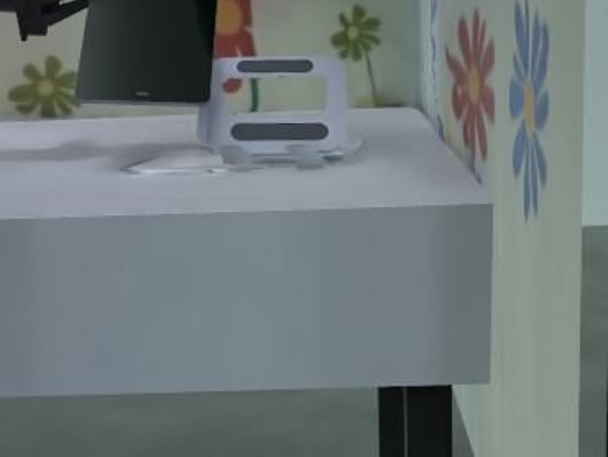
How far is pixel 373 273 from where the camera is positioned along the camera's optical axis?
3.530 ft

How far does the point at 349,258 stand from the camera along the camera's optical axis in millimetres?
1073

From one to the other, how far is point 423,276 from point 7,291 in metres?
0.356

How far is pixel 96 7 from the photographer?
1335 millimetres

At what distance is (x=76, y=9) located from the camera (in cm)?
134.9

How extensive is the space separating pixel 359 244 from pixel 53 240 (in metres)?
0.260

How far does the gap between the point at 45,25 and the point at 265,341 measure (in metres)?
0.479

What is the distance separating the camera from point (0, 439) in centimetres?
253.6

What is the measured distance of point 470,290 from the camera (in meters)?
1.079

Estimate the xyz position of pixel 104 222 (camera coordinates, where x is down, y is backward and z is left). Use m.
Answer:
(-0.005, -1.066, 0.169)

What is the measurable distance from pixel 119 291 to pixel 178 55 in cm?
32.2

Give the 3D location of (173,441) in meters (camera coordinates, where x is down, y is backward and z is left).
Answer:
(0.422, -2.501, 0.259)

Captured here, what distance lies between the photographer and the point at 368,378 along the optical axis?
43.20 inches

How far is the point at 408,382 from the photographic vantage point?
109.8cm

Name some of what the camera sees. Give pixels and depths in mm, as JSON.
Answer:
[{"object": "large black tablet", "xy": [165, 12], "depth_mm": 1334}, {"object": "white tablet stand", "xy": [317, 137], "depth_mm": 1270}]
